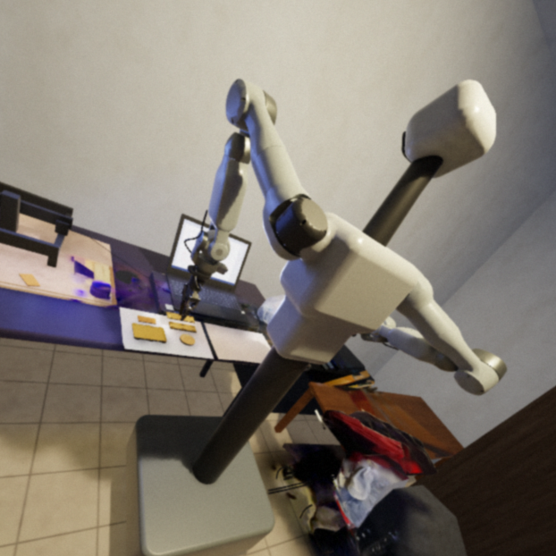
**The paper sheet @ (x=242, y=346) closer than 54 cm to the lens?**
Nope.

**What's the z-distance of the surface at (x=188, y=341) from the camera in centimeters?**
~96.9 cm.

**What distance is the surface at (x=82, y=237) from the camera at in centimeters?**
~123.0 cm.

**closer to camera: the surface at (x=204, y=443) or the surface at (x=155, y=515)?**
The surface at (x=155, y=515).

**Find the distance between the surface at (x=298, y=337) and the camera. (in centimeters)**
~75.8 cm.

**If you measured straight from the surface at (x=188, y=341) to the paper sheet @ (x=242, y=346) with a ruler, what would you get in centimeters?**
~25.2 cm.

